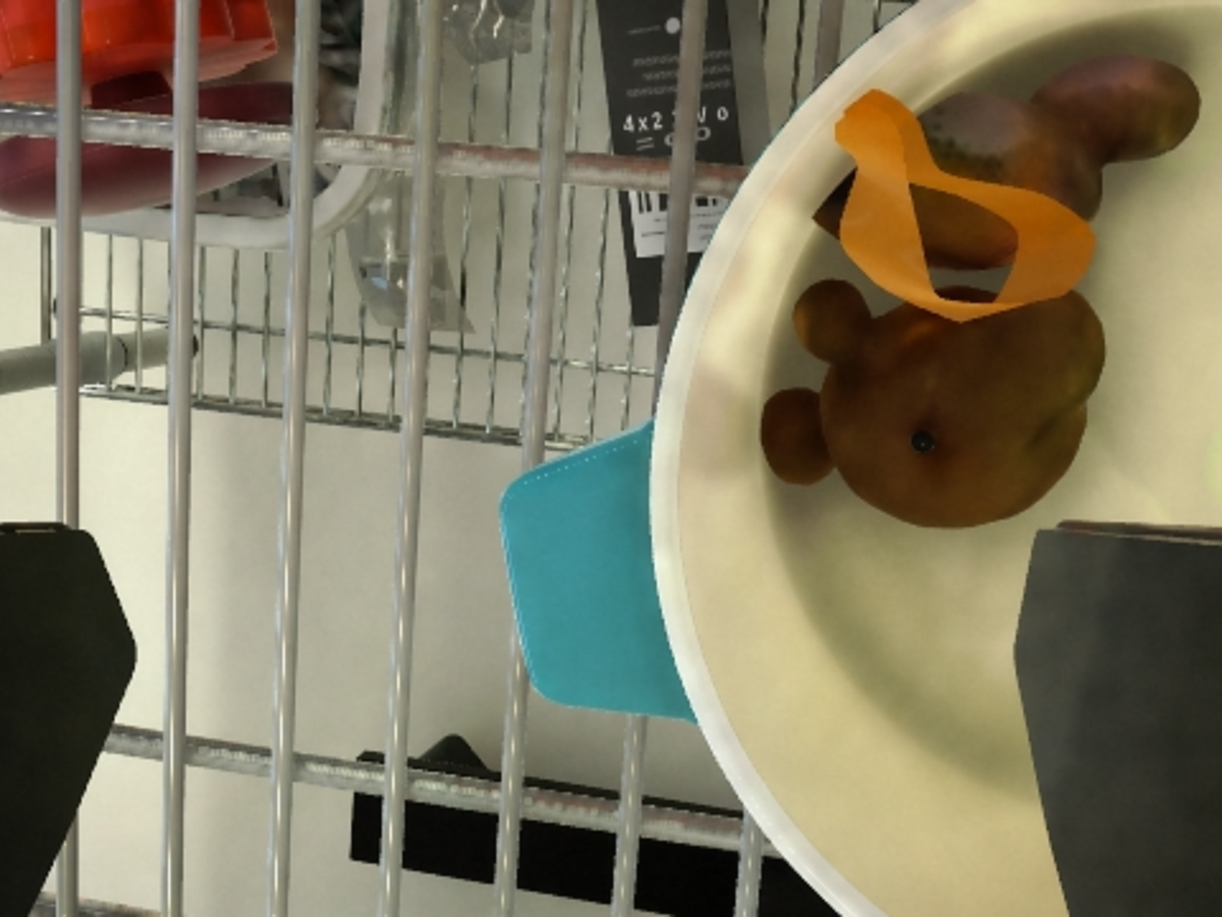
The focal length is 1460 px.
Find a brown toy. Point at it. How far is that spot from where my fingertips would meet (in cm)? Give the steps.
Where the fingertips would meet: at (569, 585), depth ≈ 9.1 cm
Brown toy: at (981, 380), depth ≈ 18.6 cm
Forward = object depth - fingertip depth = 18.6 - 9.1 = 9.5 cm
Right of the fingertips ≈ 4.2 cm
Down from the fingertips ≈ -1.8 cm
Straight-line distance = √(forward² + right² + down²) = √(9.5² + 4.2² + (-1.8)²) = 10.5 cm
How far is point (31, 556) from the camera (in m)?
0.08
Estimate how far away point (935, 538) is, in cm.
21.6
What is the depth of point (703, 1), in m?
0.21
